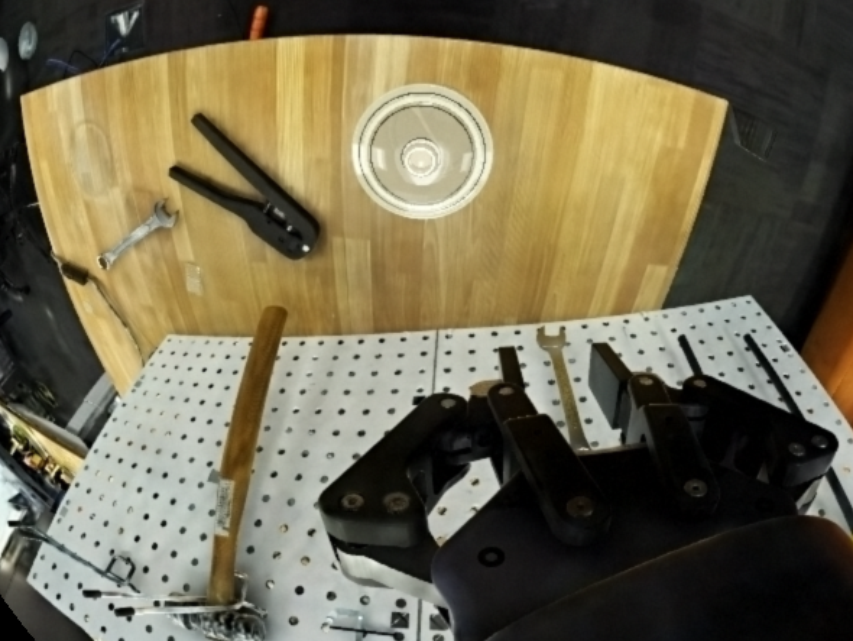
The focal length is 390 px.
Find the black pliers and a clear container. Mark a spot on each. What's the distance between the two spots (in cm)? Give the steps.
Black pliers: at (281, 213), depth ~ 35.6 cm
Clear container: at (415, 136), depth ~ 23.2 cm
Gap across the image ~ 15.5 cm
Depth gap = 35.6 - 23.2 = 12.4 cm
Distance = sqrt(gap across the image**2 + depth gap**2) = sqrt(15.5**2 + 12.4**2) = 19.8 cm
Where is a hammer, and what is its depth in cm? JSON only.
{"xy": [262, 369], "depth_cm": 30.6}
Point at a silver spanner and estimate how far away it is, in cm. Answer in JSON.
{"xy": [168, 222], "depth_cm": 35.6}
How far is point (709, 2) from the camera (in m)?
0.81
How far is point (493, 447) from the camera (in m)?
0.12
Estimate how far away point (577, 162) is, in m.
0.34
